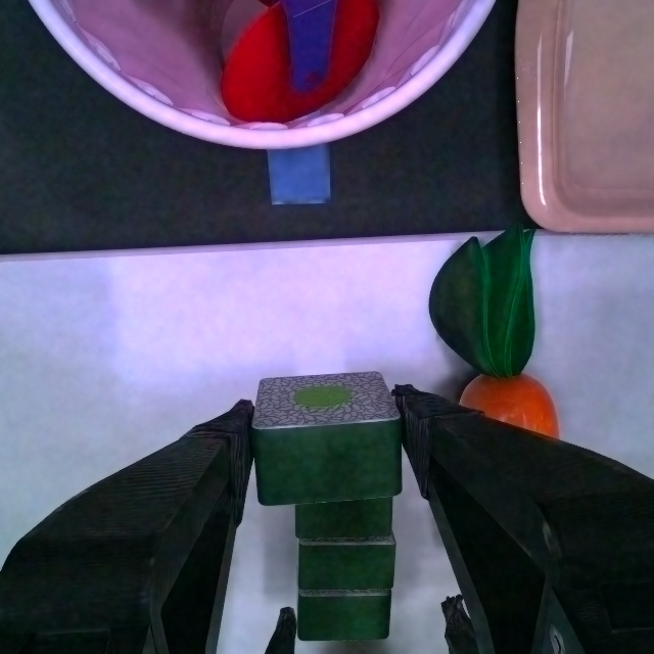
How big is the sideways gap from the hand to the sushi roll, and which way? Round it. 2 cm to the right.
lateral offset of the orange toy carrot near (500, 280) from the gripper fingers? Round it. 7 cm to the right.
fingers -> the sushi slice near (324, 557): lateral, vertical, depth? Round it. 0 cm to the right, 8 cm down and 2 cm forward.
Along the approach direction, how far must the gripper still advance to reach the sushi roll? Round it. Approx. 1 cm.
Looking down the gripper's axis, how far ahead of the tips is the orange toy carrot? Round it. Approx. 6 cm.
I'd like to know the vertical offset, gripper frame, from my fingers' line to the orange toy carrot. Round it. 1 cm up.
